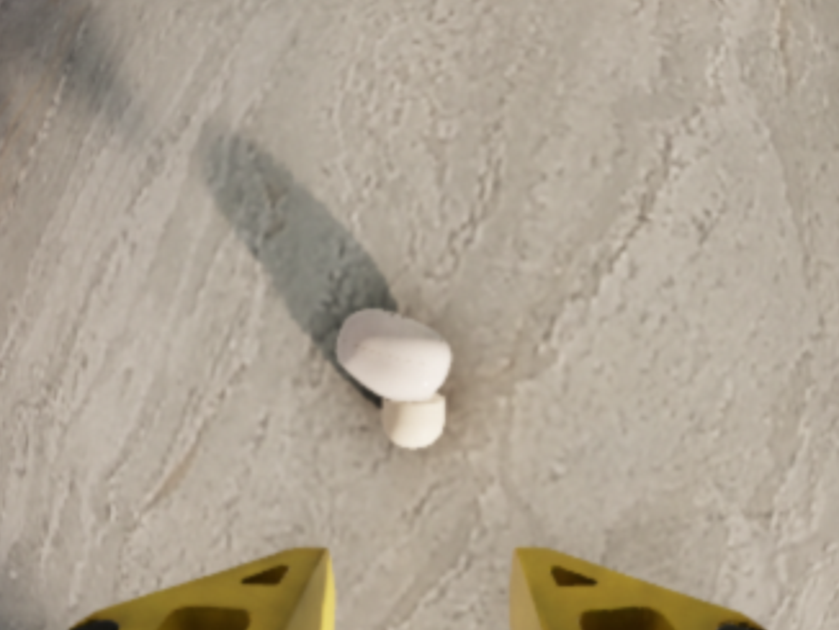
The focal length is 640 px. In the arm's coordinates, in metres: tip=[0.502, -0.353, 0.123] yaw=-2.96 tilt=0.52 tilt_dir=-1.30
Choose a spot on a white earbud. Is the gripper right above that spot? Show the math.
White earbud: pixel (420, 353)
Where the gripper would land: (431, 522)
Error right in the image ≈ 0.000 m
Error up in the image ≈ 0.035 m
Image right, in the arm's axes = (cos(yaw), sin(yaw)) = (cos(-2.96), sin(-2.96)) = (-0.984, -0.181)
Image up, in the arm's axes = (-sin(yaw), cos(yaw)) = (0.181, -0.984)
Move = error right × image right + error up × image up = 0.000 × (-0.984, -0.181) + 0.035 × (0.181, -0.984) = (0.006, -0.034) m
New position = tip + move = (0.502, -0.353) + (0.006, -0.034) = (0.508, -0.387) m
Length of the move = √(0.006² + (-0.034)²) = 0.035 m
Lined up (within 0.02 m)? 0.035 ≥ 0.02, so no
